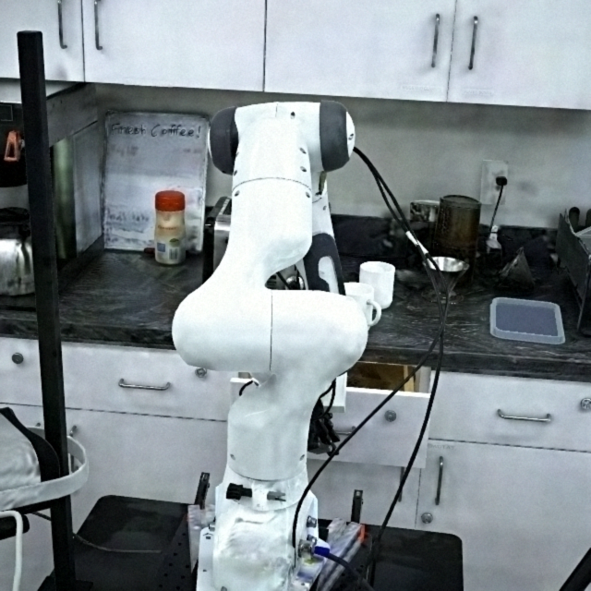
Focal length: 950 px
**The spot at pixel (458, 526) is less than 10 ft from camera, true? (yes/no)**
yes

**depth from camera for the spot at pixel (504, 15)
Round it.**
Its depth is about 6 ft.

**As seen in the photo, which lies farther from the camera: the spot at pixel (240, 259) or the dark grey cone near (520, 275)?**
The dark grey cone near (520, 275) is the farther one.

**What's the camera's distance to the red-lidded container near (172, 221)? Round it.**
Somewhere near 8 ft.

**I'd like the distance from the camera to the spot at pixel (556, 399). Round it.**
6 ft.

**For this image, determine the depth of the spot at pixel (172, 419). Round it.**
It's 7 ft away.

